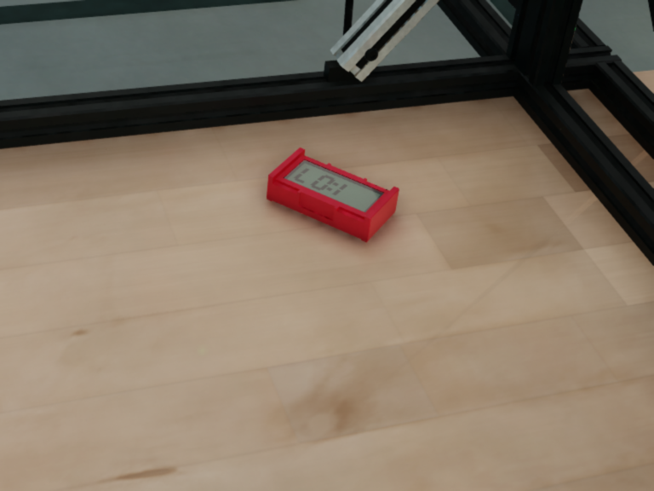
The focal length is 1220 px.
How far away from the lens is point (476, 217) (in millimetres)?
665

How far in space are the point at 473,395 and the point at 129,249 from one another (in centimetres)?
18.8

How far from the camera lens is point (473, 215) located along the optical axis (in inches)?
26.23

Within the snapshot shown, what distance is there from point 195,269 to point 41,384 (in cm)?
10.5

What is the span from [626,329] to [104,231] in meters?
0.267

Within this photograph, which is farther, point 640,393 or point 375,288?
point 375,288

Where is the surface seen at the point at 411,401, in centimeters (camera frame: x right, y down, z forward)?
(3.8, 7.1, 55.1)

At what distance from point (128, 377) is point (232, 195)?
147 mm

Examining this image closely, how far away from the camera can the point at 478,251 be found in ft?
2.104

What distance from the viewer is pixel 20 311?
0.570m

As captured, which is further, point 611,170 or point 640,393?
point 611,170

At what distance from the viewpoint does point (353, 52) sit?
706mm

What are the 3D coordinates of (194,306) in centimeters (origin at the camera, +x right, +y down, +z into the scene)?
(-6.4, 2.9, 58.5)

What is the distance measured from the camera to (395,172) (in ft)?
2.264

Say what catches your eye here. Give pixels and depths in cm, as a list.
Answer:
- red digital timer (364, 210): 63.6 cm

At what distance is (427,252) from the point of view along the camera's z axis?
636 millimetres

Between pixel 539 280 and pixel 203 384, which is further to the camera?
pixel 539 280

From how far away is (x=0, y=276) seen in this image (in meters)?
0.587
